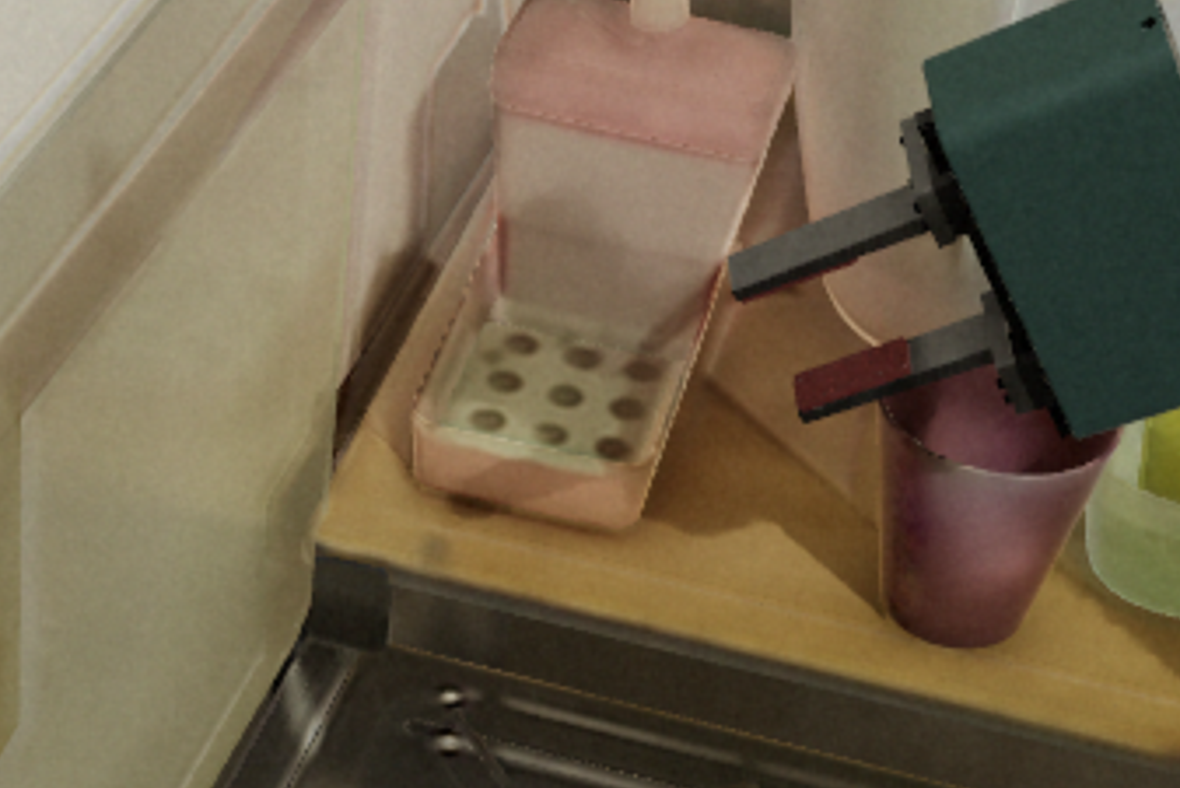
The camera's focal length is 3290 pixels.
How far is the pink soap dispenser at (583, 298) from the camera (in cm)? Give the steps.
Actual size: about 16.8 cm
Opposite edges: (529, 510), (626, 133)
Size in the image = sqrt((626 - 529)^2 + (510 - 133)^2) = 389 px
Depth = focal length * actual size / size in the image = 3290 * 16.8 / 389 = 142.1 cm
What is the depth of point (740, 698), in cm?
201.2
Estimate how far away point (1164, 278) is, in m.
1.055
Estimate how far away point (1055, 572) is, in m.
1.378
